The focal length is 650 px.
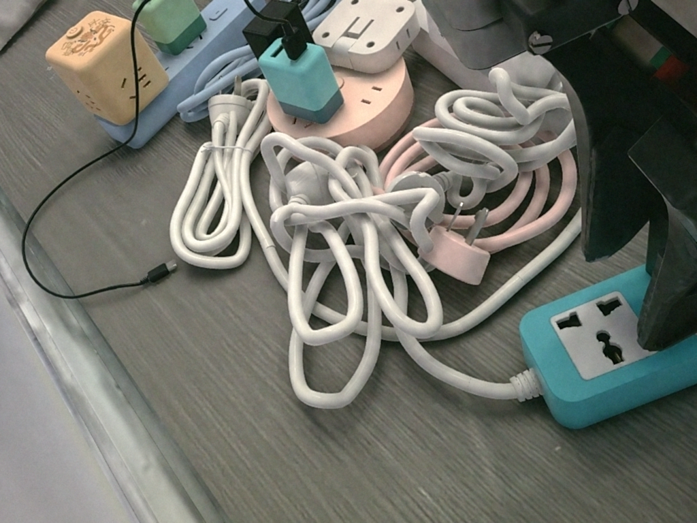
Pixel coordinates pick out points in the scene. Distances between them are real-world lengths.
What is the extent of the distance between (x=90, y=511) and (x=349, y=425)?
0.137 meters

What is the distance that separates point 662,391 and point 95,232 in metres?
0.389

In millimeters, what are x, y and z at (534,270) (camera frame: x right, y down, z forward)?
(97, 5, 339)

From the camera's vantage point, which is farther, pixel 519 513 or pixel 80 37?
pixel 80 37

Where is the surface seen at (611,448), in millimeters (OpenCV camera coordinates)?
(116, 83, 287)

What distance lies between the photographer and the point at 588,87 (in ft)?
0.694

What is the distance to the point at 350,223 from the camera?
38.6 centimetres

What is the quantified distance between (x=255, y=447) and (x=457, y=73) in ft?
0.897

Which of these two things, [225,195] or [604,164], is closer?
[604,164]

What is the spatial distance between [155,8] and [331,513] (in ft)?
1.292

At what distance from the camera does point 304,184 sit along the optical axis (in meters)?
0.375

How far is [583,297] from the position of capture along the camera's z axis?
0.298 m

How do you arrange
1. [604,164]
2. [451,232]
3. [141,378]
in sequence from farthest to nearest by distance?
[141,378] > [451,232] > [604,164]

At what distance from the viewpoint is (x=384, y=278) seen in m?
0.378

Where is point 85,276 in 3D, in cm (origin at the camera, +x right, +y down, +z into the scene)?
(-18.6, 1.0, 45.9)

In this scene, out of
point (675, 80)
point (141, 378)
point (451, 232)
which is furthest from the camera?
point (141, 378)

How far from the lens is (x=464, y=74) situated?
0.429 metres

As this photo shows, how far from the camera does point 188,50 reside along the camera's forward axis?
53.2 centimetres

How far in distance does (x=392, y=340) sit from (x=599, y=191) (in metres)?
0.142

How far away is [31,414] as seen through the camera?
361mm

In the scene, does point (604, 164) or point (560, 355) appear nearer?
point (604, 164)

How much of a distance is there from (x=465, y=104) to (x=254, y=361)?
18.9 cm

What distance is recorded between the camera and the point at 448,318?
0.350 m
